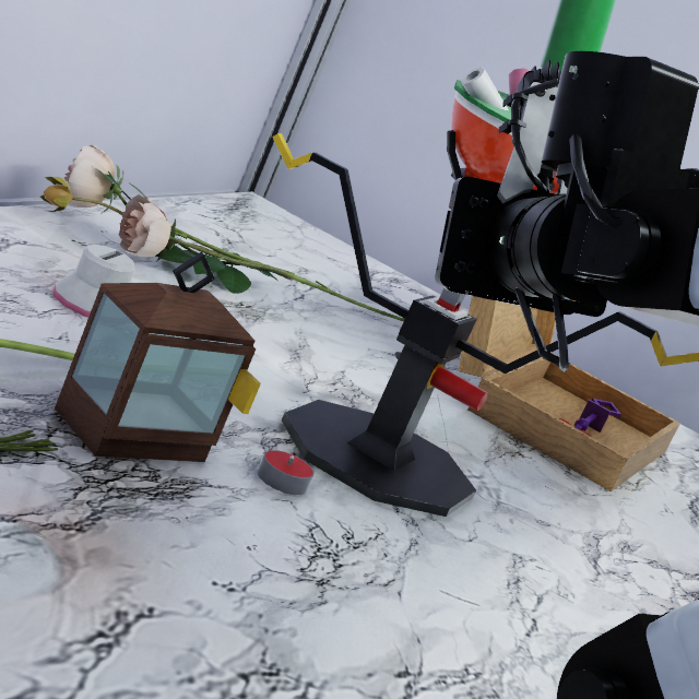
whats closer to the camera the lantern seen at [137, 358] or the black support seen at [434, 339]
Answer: The lantern
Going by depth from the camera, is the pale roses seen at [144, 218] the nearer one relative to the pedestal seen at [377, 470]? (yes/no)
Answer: No
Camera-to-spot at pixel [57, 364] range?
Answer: Around 109.6 centimeters
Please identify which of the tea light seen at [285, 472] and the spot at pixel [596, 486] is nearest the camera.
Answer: The tea light seen at [285, 472]
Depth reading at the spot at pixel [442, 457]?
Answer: Around 121.5 centimeters
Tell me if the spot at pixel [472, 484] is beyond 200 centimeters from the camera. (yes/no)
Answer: No
